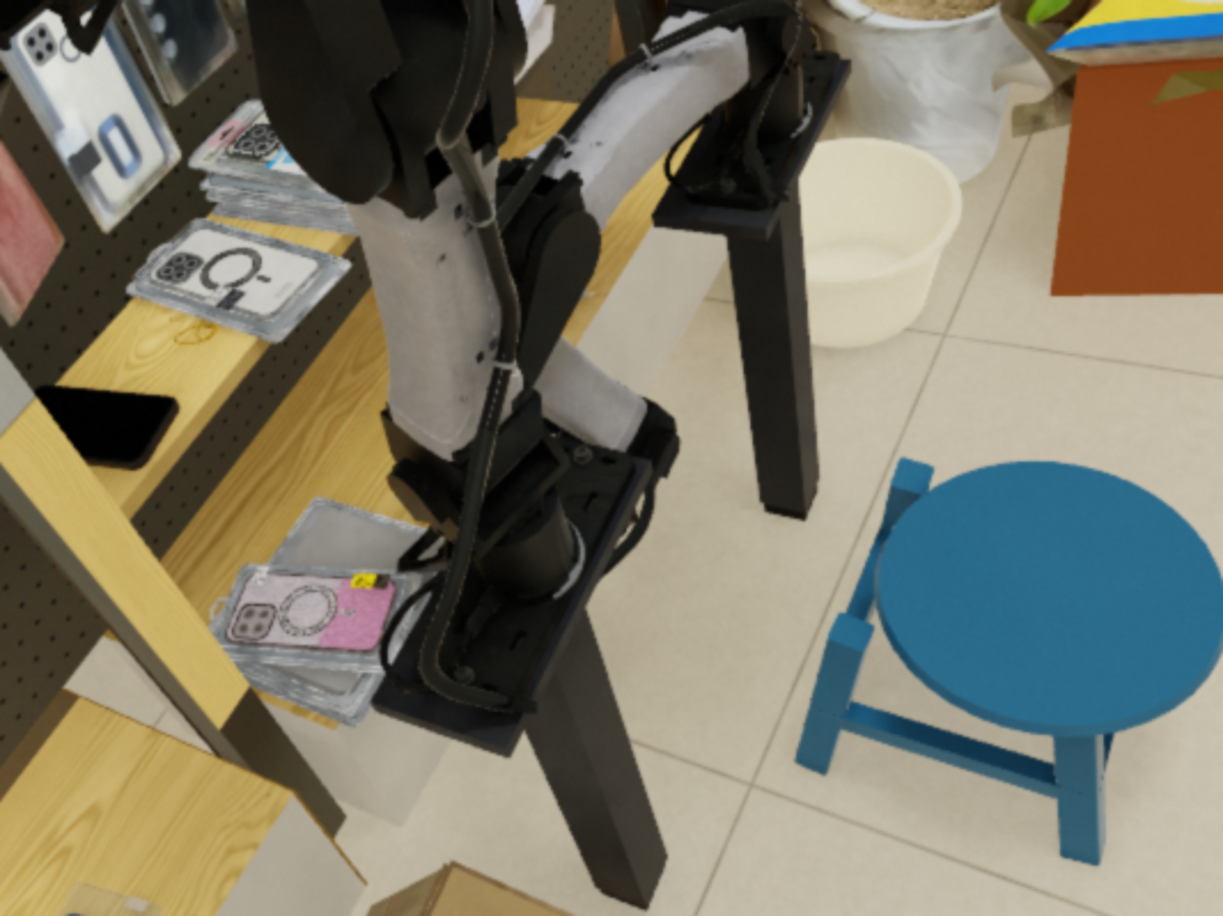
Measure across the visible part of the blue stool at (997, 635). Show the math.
Physical size ≈ 30.6 cm
Endpoints: (856, 586), (1186, 700)
Size in pixels = √((1186 − 856)² + (700 − 586)²) = 349 px
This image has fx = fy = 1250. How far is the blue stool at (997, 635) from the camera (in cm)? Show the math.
Distance = focal length × physical size / size in pixels = 1250 × 30.6 / 349 = 109.6 cm
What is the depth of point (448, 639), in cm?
76.3
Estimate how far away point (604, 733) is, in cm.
92.4
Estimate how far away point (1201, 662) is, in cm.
94.9
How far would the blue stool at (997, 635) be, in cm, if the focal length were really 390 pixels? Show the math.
Distance = focal length × physical size / size in pixels = 390 × 30.6 / 349 = 34.2 cm
